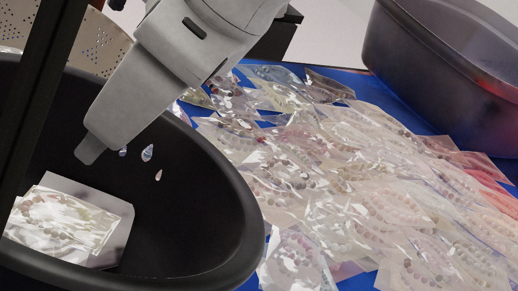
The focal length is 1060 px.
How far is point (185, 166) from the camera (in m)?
1.028
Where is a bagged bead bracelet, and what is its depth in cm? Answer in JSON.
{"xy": [282, 100], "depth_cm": 142.7}
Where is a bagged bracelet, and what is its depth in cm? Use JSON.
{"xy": [365, 142], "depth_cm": 133.4}
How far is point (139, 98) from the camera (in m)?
0.779
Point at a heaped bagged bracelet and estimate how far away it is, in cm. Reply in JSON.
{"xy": [303, 271], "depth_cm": 102.6}
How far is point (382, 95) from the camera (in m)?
1.667
